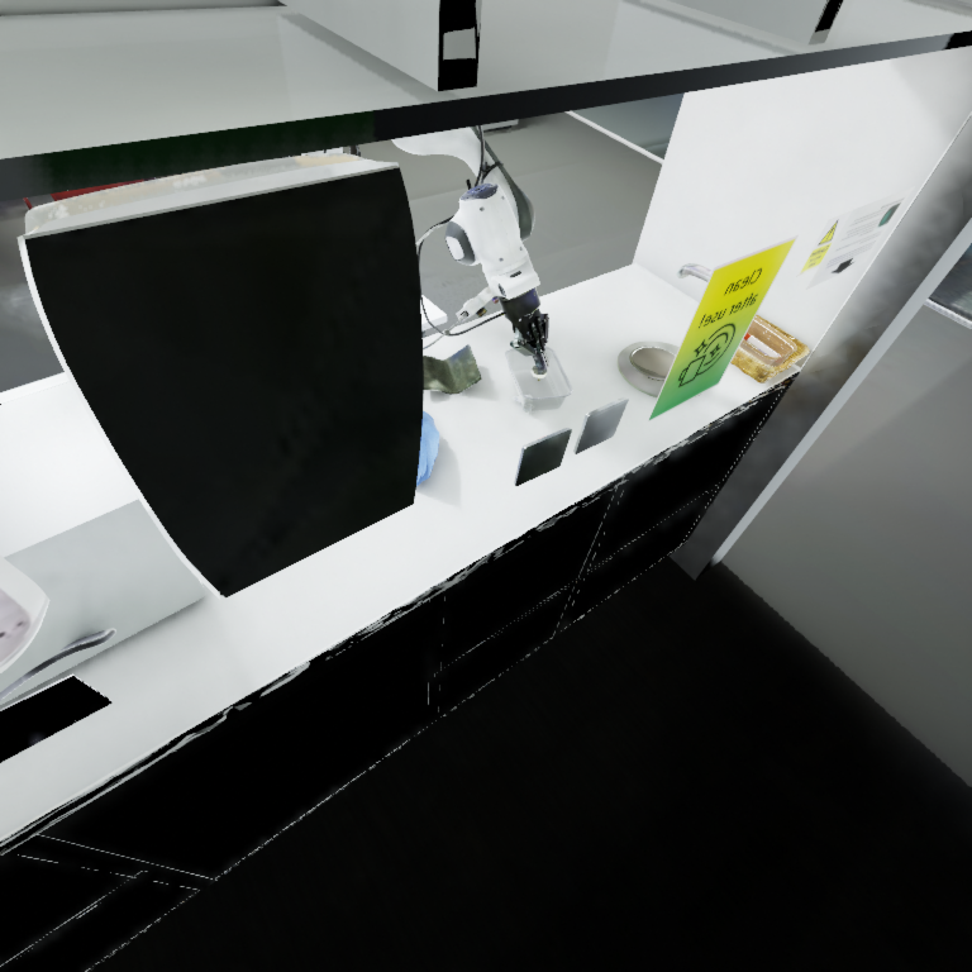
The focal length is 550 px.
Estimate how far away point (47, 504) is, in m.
0.627
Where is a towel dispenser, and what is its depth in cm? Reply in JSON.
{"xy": [266, 292], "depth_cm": 38.2}
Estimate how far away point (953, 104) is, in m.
0.944
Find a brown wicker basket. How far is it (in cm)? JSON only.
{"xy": [739, 361], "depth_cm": 131.0}
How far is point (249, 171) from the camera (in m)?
0.362
